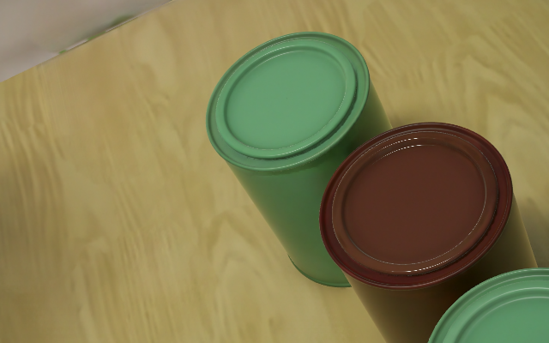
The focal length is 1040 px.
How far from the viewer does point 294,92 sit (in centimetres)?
62.0

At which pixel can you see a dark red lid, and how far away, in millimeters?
(395, 219), 543 millimeters

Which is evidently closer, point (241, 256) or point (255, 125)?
point (255, 125)

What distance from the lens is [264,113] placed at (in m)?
0.619

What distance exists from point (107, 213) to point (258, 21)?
0.681ft

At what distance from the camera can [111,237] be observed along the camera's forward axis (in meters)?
0.796

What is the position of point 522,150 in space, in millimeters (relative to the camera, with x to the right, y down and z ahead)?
(168, -14, 708)

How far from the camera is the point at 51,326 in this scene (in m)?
0.767

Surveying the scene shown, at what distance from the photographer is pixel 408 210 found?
54.3 cm

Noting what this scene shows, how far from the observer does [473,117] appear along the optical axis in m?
0.738

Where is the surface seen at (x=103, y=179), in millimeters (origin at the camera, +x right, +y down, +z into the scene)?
(-137, 7, 834)

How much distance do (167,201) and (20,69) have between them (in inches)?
9.54

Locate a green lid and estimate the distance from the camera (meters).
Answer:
[284,113], 0.613 meters

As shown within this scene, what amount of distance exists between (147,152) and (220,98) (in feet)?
0.698

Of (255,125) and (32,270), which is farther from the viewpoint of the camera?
(32,270)

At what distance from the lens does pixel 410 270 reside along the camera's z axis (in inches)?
20.39

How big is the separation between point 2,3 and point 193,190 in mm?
244

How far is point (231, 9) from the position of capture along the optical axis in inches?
35.33
